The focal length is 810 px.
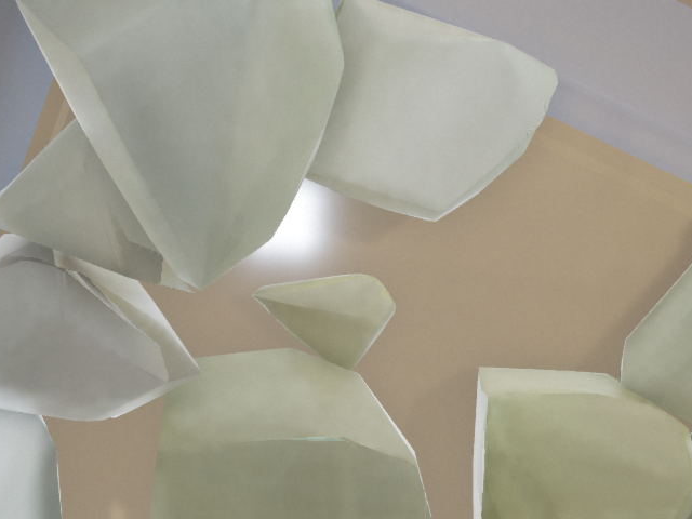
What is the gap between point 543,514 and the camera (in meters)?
0.107

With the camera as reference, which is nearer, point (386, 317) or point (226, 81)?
point (226, 81)

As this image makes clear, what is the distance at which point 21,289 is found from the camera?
0.102m

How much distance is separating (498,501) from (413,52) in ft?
0.199

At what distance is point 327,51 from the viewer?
3.80 inches

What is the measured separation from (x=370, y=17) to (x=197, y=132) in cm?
2.6

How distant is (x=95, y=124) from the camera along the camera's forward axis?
9.6 cm

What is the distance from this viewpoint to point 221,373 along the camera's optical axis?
0.116 metres

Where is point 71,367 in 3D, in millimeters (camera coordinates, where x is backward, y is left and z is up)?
(-103, 35, -14)

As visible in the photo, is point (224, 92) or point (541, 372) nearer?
point (224, 92)

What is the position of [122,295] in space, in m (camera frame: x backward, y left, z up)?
(-0.109, 0.030, -0.005)

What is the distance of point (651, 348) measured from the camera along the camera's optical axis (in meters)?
0.113

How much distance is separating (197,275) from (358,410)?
3.1cm

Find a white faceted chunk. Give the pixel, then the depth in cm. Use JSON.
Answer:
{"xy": [25, 359], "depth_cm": 10.2}

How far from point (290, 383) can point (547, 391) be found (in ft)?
0.114

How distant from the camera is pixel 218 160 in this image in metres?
0.093

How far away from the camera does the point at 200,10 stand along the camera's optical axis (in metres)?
0.089
